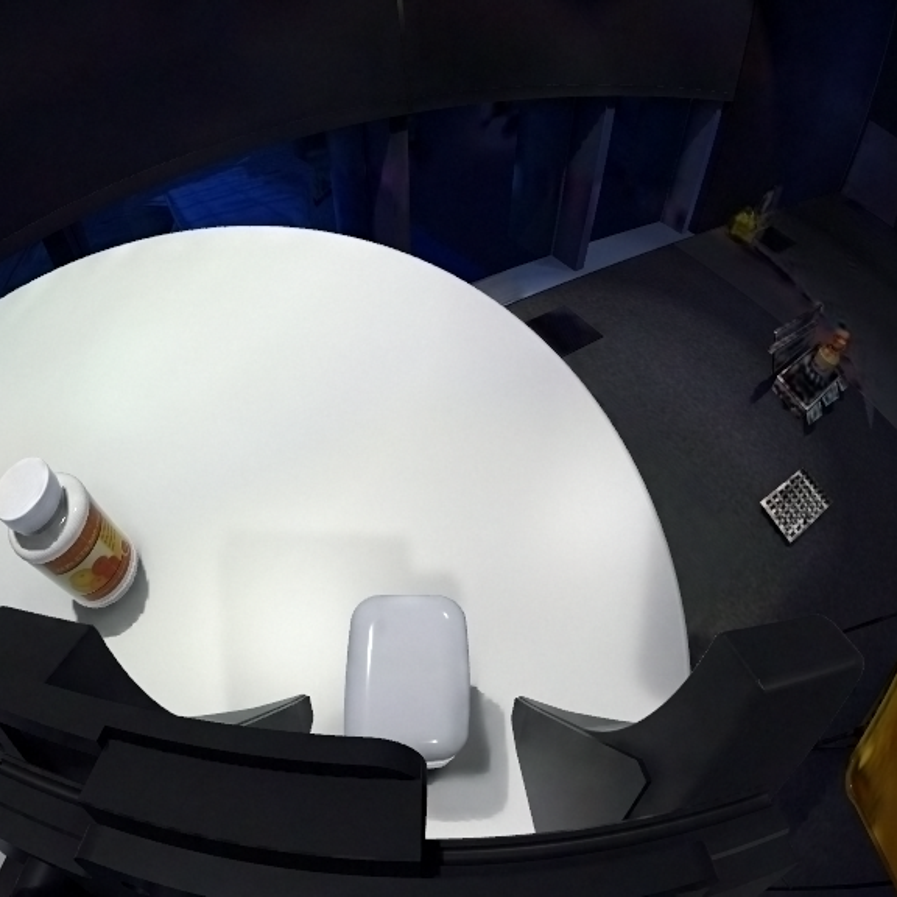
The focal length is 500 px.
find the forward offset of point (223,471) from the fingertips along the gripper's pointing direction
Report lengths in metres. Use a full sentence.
Counting only the direction the gripper points, point (223,471) is ahead of the jaw tips by 0.186 m.

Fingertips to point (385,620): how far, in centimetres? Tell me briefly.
Point (385,620) lies roughly 3.2 cm from the fingertips.

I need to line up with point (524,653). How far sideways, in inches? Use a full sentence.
The off-center distance of point (524,653) from the gripper centerline is 2.3 in to the right.

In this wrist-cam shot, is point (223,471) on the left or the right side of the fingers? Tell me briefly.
Point (223,471) is positioned to the gripper's left.

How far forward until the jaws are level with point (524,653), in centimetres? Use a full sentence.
To be level with point (524,653), the gripper must still advance 8.4 cm.

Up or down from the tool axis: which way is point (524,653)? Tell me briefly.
Move the gripper down.

